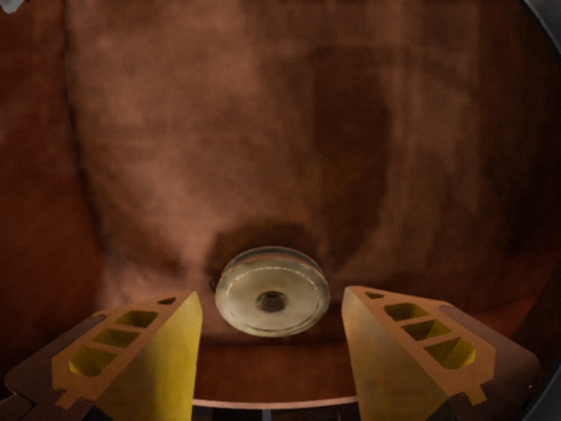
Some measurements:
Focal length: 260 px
Compute the depth of the cream round spool at pixel (257, 311) in camera coordinates. A rough figure will do.
~10 centimetres
What's the distance to point (455, 11) from the camera position? A rough figure will do.
~6 centimetres
Camera-to-point (181, 37) range? A rough figure will do.
~6 centimetres
Determine whether point (357, 121) is located at a distance greater than 4.3 centimetres from the camera. Reply YES or NO.
YES
Depth of point (282, 224) from the viewer? A rough figure will do.
~9 centimetres
How far are the cream round spool at pixel (257, 311) and point (166, 159) from each other? A rough figure will do.
~6 centimetres
Can you tell how far point (78, 259) is from the camera? A rough figure will do.
~7 centimetres
I want to know how far point (24, 255) is from the camera. A rough figure will do.
~5 centimetres
